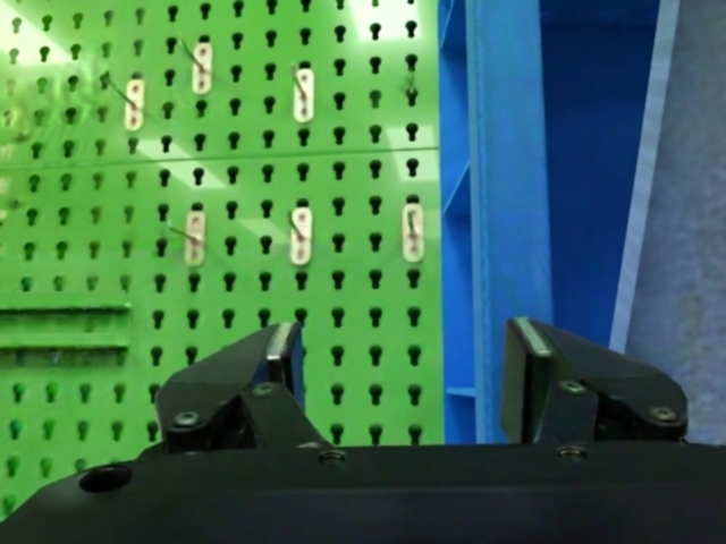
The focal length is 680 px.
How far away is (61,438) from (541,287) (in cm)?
89.4

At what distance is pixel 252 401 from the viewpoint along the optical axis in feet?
0.37

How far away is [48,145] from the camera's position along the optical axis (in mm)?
1000

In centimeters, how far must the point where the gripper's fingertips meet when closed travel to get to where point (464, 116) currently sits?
17.2

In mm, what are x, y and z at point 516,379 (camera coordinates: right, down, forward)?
(34, 23, 149)

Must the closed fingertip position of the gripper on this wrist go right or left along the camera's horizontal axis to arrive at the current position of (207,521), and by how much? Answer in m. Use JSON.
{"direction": "left", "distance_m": 0.023}

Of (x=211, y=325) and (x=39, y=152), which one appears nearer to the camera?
(x=211, y=325)

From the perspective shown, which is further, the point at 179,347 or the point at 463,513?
the point at 179,347

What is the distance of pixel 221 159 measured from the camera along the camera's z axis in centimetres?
95.7

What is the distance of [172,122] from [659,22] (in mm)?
917

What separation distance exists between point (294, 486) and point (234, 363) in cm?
6.9

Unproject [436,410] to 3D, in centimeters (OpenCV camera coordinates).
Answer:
(9.2, 17.5, 86.3)

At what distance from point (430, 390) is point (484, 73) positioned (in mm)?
695

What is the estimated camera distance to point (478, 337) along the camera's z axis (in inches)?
7.97

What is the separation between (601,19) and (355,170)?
62.5cm

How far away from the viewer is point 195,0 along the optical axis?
100.4cm

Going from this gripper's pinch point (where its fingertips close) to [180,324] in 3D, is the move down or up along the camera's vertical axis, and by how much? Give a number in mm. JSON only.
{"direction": "down", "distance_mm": 46}

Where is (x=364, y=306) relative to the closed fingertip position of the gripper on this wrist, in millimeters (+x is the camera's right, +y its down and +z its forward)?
(-7, 20, 733)

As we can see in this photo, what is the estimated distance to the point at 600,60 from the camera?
315 mm

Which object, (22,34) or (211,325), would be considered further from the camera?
(22,34)

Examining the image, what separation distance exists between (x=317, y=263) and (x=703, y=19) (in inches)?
31.32

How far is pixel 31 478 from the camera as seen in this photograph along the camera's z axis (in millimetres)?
928

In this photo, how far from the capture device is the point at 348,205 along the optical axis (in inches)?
36.26

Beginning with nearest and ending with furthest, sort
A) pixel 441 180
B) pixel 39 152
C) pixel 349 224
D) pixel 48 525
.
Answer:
pixel 48 525 < pixel 441 180 < pixel 349 224 < pixel 39 152

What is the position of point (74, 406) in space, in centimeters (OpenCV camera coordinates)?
(-39.5, 18.4, 93.5)

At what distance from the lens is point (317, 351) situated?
2.943 feet

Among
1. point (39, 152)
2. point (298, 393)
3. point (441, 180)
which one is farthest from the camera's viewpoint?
point (39, 152)
